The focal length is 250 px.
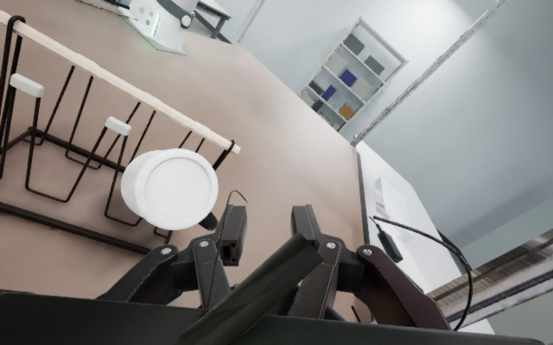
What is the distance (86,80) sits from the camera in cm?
50.4

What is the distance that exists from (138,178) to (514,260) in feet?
1.618

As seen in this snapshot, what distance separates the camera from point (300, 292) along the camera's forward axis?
3.94 inches

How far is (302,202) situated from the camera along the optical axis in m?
0.733

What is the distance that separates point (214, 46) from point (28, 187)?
124.7 centimetres

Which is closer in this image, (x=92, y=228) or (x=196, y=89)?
(x=92, y=228)

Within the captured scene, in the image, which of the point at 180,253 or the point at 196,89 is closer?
the point at 180,253

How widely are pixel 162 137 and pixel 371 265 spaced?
51.6 cm

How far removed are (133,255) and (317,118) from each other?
5.132ft

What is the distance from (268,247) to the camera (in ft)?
1.653

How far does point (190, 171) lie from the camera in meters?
0.271

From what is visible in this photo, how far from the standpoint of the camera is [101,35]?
26.08 inches

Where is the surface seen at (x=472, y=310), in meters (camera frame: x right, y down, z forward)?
(0.292, 0.207, 0.371)

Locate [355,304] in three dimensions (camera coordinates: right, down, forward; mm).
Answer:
(174, 292, 546)

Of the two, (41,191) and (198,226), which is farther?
(198,226)

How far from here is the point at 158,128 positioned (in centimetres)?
54.3

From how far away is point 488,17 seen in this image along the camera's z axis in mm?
1391
